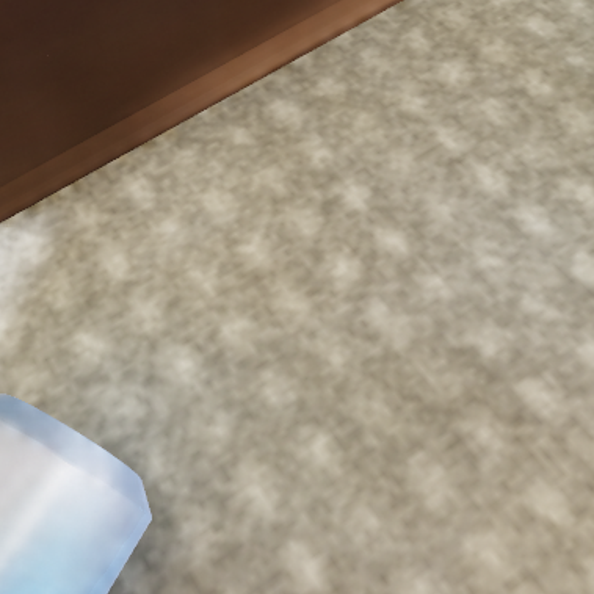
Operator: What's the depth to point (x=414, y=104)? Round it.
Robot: Close to 12 in.
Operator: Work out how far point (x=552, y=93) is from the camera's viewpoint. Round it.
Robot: 12 in.
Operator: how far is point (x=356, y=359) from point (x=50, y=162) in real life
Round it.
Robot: ~6 in
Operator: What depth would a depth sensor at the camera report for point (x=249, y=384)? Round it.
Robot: The depth is 9 in.
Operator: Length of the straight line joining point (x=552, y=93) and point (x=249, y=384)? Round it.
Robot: Around 7 in.
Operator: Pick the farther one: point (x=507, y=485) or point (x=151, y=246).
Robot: It's point (x=151, y=246).
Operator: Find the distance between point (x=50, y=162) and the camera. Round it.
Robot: Its depth is about 11 in.
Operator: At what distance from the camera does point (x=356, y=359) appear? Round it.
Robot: Around 9 in.
